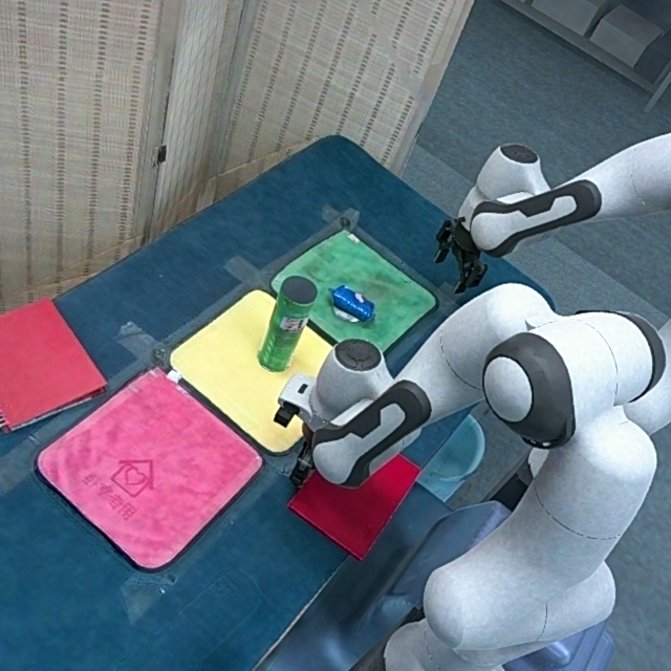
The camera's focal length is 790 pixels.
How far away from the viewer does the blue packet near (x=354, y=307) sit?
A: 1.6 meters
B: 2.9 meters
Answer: A
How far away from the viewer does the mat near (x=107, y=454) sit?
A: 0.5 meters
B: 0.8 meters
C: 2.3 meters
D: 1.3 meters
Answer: D
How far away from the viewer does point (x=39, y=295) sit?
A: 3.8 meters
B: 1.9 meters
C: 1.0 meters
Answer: B
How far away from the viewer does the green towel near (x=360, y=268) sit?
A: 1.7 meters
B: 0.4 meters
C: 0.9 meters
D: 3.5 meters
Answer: A
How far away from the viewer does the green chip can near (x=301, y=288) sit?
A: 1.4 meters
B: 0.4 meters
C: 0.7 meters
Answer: A
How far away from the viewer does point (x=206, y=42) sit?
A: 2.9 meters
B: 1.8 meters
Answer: B
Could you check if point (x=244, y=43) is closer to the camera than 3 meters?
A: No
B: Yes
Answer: B
